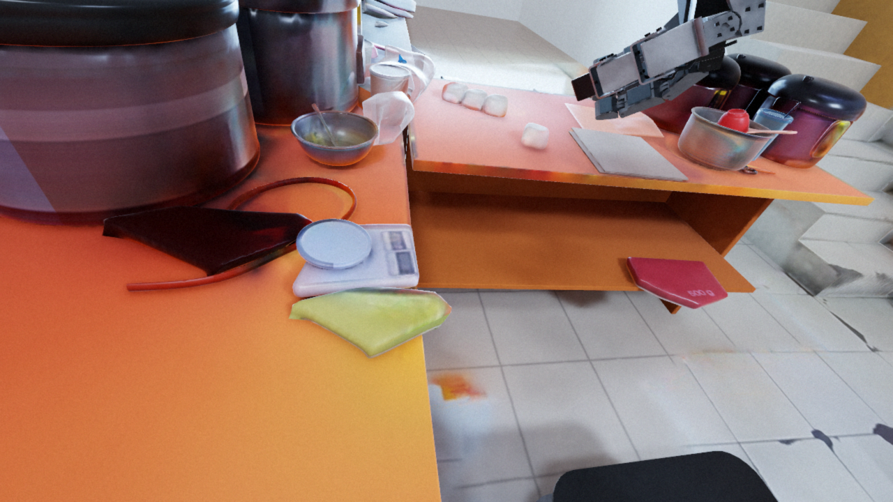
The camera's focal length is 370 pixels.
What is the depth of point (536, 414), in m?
1.370
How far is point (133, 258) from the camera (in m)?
0.569
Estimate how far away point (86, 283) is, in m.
0.522
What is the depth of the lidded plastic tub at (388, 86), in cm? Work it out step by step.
Actual span ≈ 10.5 cm
Edges: (370, 85), (408, 84)
Span in pixels = sqrt((408 - 370)^2 + (85 - 84)^2) = 38 px
Distance = focal length * actual span / span in pixels = 370 * 10.5 / 38 = 102.2 cm
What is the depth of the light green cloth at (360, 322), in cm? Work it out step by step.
Actual span ≈ 18.6 cm
Edges: (313, 322), (443, 322)
Span in pixels = 443 - 313 = 130 px
Distance = focal length * actual span / span in pixels = 370 * 18.6 / 130 = 52.9 cm
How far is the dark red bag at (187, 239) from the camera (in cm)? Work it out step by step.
Actual span ≈ 29.0 cm
Edges: (101, 234), (285, 246)
Span in pixels = sqrt((285 - 101)^2 + (246 - 234)^2) = 184 px
Distance = focal length * actual span / span in pixels = 370 * 29.0 / 184 = 58.3 cm
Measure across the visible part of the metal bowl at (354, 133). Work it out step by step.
Actual span ≈ 16.8 cm
Edges: (296, 138), (376, 138)
Span in pixels = 376 - 296 = 80 px
